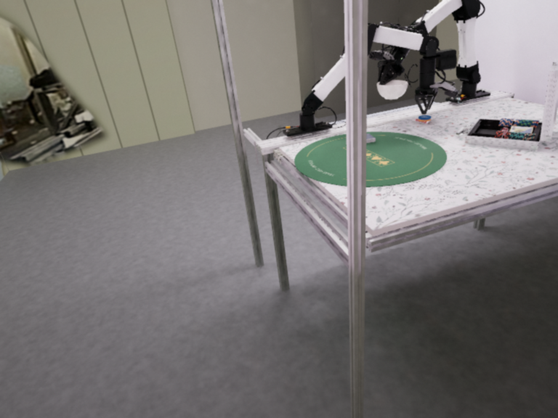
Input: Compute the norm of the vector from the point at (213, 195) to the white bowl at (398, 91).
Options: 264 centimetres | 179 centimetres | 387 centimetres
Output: 179 centimetres
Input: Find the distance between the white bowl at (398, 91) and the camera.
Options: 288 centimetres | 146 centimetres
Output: 146 centimetres
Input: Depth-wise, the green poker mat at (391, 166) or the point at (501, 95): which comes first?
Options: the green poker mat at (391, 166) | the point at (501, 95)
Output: the green poker mat at (391, 166)
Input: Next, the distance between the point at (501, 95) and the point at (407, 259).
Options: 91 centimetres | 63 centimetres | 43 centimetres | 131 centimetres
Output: 91 centimetres
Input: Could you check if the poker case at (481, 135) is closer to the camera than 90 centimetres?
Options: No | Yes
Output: No
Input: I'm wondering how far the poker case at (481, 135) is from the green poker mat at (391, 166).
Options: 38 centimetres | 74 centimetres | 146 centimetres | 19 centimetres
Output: 38 centimetres
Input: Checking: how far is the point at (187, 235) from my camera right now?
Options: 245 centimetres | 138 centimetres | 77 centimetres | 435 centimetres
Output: 245 centimetres
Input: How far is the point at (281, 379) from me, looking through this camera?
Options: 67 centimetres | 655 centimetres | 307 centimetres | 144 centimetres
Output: 144 centimetres
